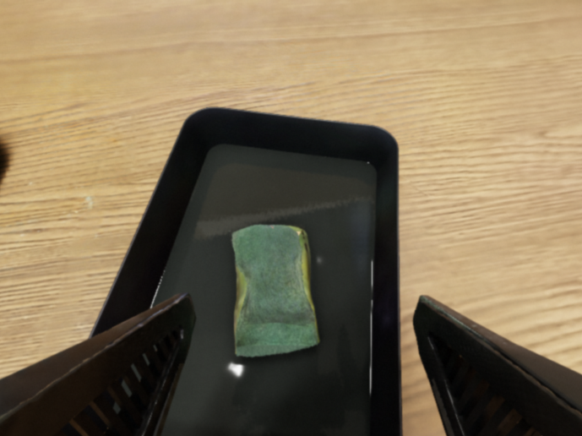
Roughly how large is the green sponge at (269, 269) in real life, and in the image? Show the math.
Physical span: about 9.0 cm
Edges: (265, 224), (278, 353)
Span in pixels = sqrt((278 - 265)^2 + (353 - 224)^2) = 130 px
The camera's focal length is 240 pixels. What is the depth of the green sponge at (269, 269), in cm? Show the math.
Depth = focal length * physical span / span in pixels = 240 * 9.0 / 130 = 16.6 cm
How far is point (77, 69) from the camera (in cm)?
29.2
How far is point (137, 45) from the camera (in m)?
0.313
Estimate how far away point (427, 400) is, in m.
0.171
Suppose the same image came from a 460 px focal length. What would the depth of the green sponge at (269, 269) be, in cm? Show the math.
Depth = focal length * physical span / span in pixels = 460 * 9.0 / 130 = 31.8 cm
